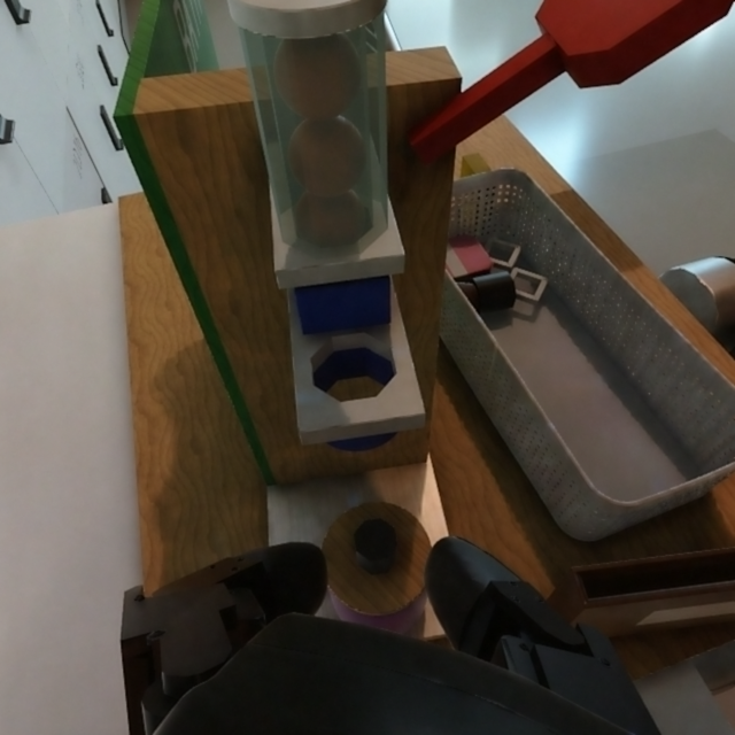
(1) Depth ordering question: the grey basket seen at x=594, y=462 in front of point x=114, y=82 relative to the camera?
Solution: yes
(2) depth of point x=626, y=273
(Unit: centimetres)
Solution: about 41.4 cm
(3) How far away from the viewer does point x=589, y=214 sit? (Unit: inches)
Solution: about 18.0 in
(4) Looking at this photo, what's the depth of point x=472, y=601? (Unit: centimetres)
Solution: about 14.1 cm
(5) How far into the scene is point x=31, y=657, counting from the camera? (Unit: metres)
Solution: about 0.278 m
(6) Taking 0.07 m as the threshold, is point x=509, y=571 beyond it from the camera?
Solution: yes
